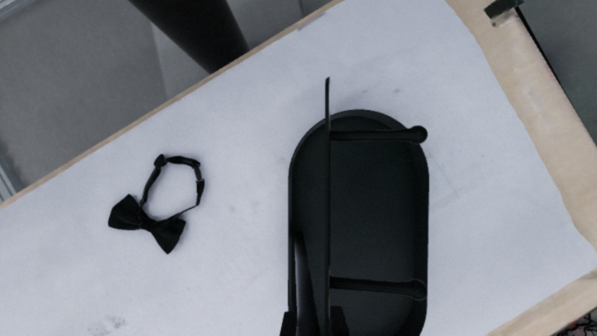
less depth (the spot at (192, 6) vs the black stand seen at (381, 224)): black stand seen at (381, 224)
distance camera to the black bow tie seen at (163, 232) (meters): 0.312
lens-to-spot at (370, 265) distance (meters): 0.283
